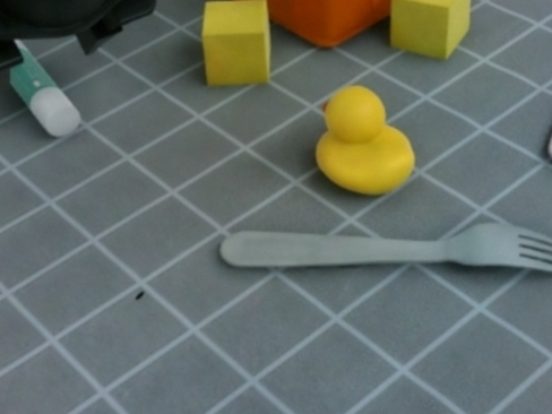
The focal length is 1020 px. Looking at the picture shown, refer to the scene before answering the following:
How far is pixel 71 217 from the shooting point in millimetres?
499

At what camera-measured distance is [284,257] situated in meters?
0.46

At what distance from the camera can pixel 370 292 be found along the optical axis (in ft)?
1.48

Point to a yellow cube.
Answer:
(417, 20)

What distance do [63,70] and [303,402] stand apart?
277 millimetres

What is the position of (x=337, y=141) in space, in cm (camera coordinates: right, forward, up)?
(3.0, 49.0, 3.1)

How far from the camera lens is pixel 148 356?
431mm

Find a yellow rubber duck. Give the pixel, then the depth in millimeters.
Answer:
[354, 136], 484 millimeters

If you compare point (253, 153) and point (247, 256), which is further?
point (253, 153)

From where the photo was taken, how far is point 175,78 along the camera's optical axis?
580 millimetres

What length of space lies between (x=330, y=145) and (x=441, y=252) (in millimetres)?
78

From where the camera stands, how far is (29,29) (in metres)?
0.42

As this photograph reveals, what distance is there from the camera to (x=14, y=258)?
0.48m

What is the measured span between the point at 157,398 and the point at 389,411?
93 mm

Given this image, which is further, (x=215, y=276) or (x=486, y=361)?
(x=215, y=276)

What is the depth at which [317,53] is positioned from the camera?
58.8 centimetres

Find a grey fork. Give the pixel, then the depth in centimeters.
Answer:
(467, 251), 44.9 centimeters

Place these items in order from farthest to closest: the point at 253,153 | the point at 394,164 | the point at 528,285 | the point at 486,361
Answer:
the point at 253,153, the point at 394,164, the point at 528,285, the point at 486,361

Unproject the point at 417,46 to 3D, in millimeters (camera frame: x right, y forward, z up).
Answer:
(80, 577, 90)

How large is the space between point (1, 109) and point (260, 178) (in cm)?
16.3
